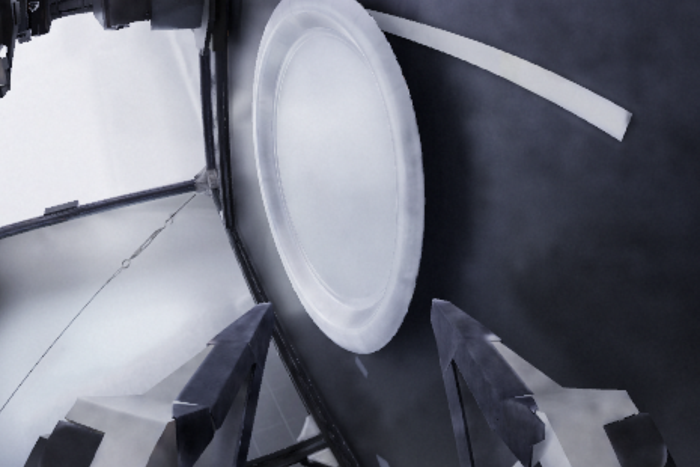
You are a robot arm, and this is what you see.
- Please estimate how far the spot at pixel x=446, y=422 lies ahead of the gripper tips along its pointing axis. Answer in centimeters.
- 0.8 cm
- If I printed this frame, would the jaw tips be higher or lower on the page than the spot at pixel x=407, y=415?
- Higher
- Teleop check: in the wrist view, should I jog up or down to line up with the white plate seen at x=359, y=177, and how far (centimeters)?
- Up by 1.8 cm
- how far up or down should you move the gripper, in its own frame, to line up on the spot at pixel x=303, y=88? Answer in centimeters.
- Up by 6.4 cm
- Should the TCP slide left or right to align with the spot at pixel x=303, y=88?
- Left
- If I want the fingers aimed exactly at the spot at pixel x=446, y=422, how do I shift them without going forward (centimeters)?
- Right by 5.9 cm, down by 10.0 cm
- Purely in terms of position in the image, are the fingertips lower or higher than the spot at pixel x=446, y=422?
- Higher
